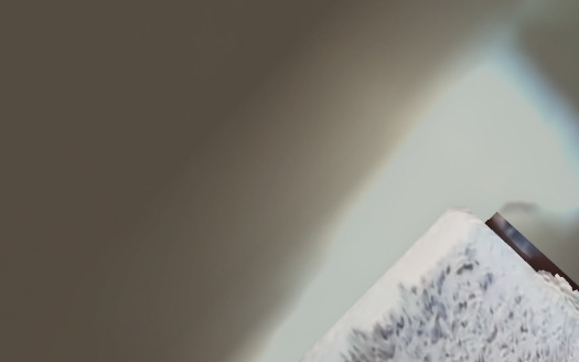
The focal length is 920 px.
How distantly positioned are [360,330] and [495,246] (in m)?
0.259

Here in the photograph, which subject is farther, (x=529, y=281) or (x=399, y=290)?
(x=399, y=290)

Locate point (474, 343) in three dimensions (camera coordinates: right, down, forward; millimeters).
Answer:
(263, 231, 1303)

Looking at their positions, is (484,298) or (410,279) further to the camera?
(410,279)

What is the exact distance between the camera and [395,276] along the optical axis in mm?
1488

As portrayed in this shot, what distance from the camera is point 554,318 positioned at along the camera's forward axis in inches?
47.90

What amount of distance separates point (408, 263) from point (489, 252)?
15.2 cm

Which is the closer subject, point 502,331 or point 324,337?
point 502,331

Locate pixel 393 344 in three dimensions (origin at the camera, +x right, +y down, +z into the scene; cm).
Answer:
(16.0, 25.2, 141.4)

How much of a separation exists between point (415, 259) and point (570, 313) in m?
0.320

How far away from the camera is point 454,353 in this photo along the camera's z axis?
4.337ft

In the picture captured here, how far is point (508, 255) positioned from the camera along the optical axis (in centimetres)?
136.4

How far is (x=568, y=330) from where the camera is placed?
3.887ft

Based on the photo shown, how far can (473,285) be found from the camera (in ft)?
4.497

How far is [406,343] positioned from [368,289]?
0.145 meters

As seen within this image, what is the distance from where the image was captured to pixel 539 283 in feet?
4.226

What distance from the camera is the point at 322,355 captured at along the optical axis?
150.1 cm

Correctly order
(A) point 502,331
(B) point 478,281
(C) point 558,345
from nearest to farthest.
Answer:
(C) point 558,345, (A) point 502,331, (B) point 478,281

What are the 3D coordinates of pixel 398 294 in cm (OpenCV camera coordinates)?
(17.4, 18.0, 146.0)

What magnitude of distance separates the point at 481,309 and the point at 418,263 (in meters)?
0.162

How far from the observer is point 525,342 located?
1.229 metres

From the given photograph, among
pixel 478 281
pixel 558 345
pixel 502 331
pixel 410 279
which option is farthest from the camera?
pixel 410 279

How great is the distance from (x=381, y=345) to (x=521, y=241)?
0.269 meters
